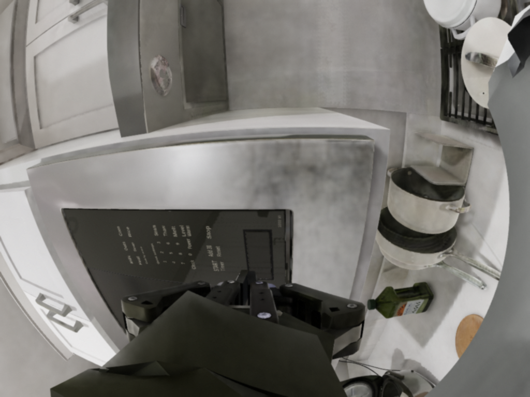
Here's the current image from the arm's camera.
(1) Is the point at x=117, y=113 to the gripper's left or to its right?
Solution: Left.
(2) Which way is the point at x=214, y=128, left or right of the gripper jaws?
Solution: Left.
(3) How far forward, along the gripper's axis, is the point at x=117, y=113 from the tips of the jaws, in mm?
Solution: 81 mm.
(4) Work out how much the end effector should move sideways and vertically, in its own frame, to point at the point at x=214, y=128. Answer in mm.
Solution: 43 mm left and 150 mm up.
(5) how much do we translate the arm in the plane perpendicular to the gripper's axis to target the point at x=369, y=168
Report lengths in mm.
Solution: 110 mm right and 98 mm up.
